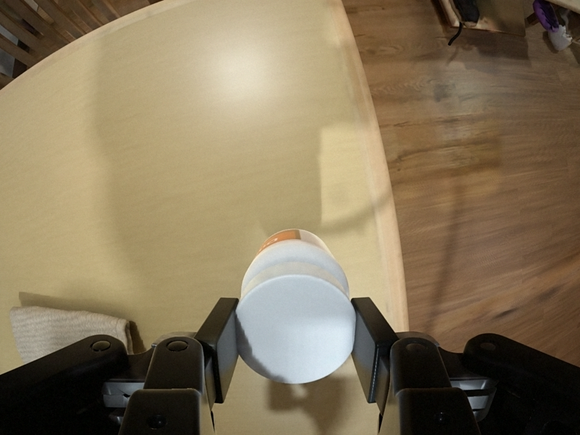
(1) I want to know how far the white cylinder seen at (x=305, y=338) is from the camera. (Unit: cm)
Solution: 9.4 cm
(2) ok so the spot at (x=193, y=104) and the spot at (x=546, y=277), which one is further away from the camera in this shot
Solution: the spot at (x=546, y=277)
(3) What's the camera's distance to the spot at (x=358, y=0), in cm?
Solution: 94.9 cm
